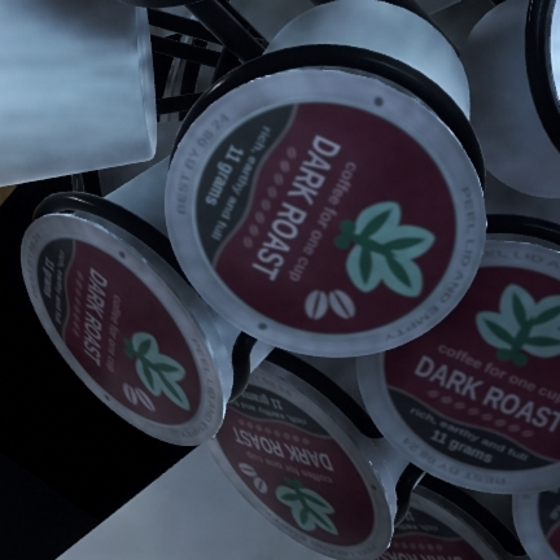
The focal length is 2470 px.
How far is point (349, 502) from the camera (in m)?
0.47
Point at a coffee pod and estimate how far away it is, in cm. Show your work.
Location: (112, 344)
Opposite edges: (24, 233), (224, 413)
Span in pixels = sqrt((224 - 24)**2 + (413 - 233)**2) = 269 px
Real span ~ 5.0 cm
Distance = focal length * real span / span in pixels = 2470 * 5.0 / 269 = 45.9 cm
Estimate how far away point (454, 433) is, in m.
0.43
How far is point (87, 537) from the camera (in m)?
0.82
